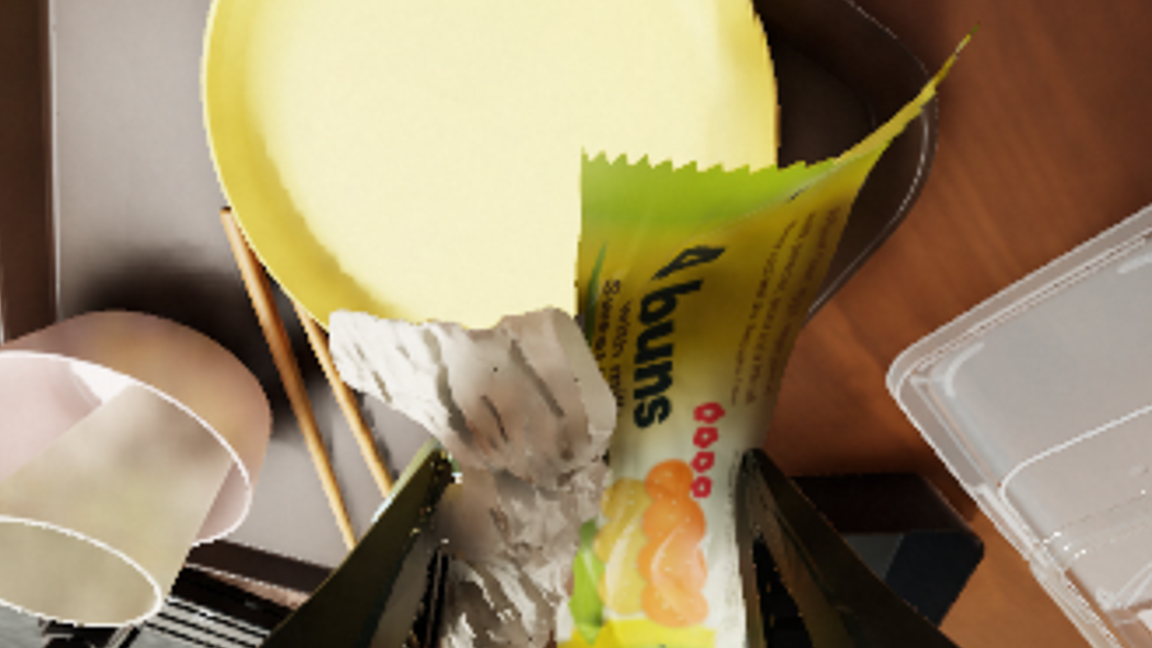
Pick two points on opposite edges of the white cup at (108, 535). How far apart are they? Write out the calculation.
True span ≈ 7.6 cm
Opposite edges: (42, 449), (161, 605)
Span in pixels = sqrt((161 - 42)^2 + (605 - 449)^2) = 196 px
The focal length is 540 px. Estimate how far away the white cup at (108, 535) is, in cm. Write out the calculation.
Distance from the camera = focal length * true span / span in pixels = 540 * 7.6 / 196 = 20.9 cm
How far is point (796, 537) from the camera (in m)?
0.077
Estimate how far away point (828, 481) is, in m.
0.297
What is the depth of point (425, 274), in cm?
22.4
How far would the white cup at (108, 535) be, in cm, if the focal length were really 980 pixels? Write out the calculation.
Distance from the camera = focal length * true span / span in pixels = 980 * 7.6 / 196 = 38.0 cm
